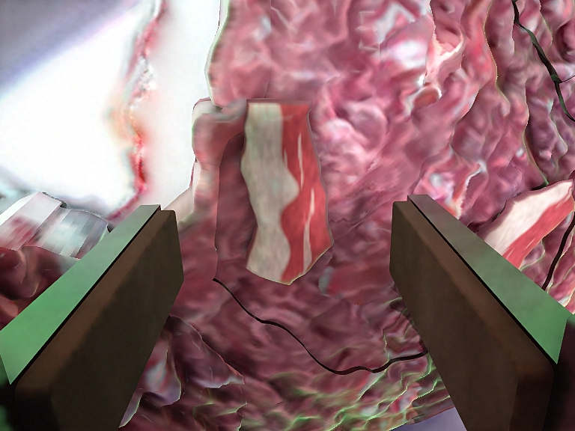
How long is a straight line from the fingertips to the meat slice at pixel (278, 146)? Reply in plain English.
Approximately 3.6 cm.
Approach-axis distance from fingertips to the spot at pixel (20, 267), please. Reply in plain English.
Something like 1.9 cm.
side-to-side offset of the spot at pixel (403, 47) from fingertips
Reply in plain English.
It's 3.3 cm to the right.
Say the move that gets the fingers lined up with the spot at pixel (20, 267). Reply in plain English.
You'd go 6.5 cm to the left and 1.5 cm down.
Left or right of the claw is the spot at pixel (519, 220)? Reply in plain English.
Right, as far as I can tell.
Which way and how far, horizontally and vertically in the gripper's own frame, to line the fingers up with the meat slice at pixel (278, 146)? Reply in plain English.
To line the gripper up with the meat slice at pixel (278, 146) in its own frame, it should move 0.2 cm to the left and 1.2 cm up.
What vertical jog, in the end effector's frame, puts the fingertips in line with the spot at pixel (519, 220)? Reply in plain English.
The gripper's vertical error to the spot at pixel (519, 220), expressed in its own frame, is 1.7 cm down.
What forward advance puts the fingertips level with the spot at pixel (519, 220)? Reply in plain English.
That'd be 5.4 cm.
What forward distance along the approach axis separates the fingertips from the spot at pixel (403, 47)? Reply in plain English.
Around 5.0 cm forward.
